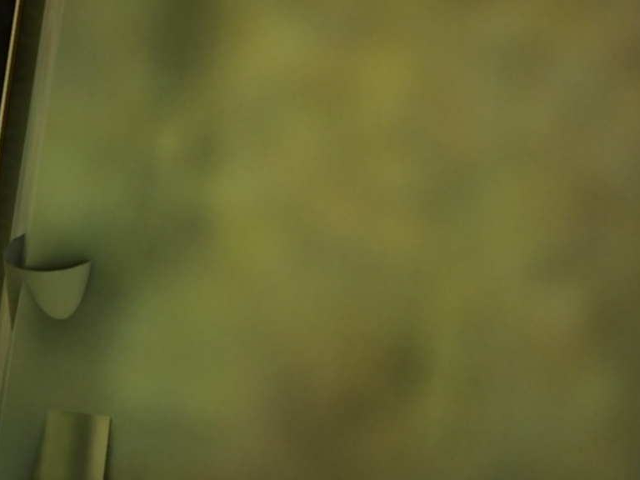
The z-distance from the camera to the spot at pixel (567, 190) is 4.23 meters.
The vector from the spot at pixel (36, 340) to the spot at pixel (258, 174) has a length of 0.41 meters.
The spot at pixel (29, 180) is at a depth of 4.31 meters.
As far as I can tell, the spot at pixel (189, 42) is 4.11 meters from the camera.
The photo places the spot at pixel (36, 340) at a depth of 4.15 meters.
